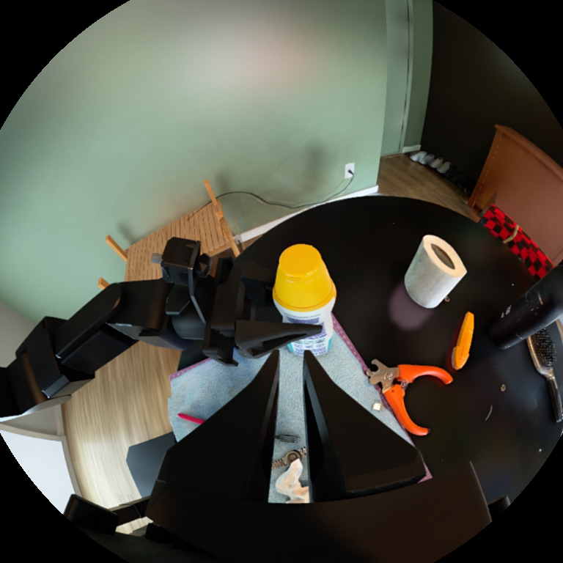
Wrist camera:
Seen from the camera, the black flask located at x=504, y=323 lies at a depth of 231 millimeters.
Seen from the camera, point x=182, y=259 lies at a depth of 134 millimeters.
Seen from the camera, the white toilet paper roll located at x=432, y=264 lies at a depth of 260 millimeters.
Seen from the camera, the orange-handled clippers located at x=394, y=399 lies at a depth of 249 millimeters.
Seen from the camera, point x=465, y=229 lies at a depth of 403 millimeters.
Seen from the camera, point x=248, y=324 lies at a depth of 179 millimeters.
